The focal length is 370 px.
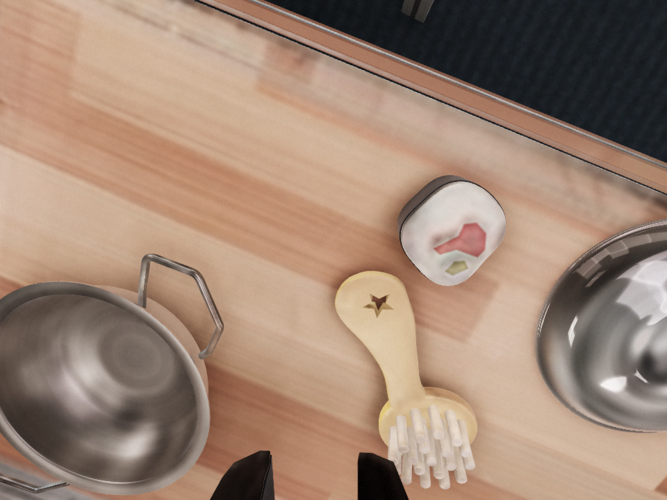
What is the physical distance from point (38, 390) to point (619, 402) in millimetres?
240

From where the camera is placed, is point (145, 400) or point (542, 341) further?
point (145, 400)

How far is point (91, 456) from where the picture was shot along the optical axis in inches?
6.52

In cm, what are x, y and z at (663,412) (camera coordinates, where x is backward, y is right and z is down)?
(-13.7, 12.5, 6.1)

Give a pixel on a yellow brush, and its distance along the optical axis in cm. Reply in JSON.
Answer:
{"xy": [407, 419], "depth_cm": 15.1}

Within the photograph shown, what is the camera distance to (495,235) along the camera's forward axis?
4.55 inches

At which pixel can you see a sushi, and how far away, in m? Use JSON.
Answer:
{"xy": [462, 209], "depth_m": 0.115}

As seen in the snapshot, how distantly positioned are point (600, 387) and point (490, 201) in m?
0.089

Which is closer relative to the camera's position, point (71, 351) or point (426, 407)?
point (426, 407)

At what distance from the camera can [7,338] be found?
0.150 metres

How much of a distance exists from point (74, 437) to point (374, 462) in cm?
14.2

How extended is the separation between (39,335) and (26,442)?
43 millimetres

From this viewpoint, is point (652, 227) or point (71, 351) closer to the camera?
point (652, 227)

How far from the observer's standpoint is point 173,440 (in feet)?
0.546

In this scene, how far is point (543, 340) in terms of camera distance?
0.144m

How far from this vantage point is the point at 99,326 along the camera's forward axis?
168 mm

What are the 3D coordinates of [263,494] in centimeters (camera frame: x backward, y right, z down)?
(-9.8, -1.8, 6.4)

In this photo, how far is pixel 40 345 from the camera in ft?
0.537

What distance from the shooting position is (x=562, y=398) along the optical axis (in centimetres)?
15.0
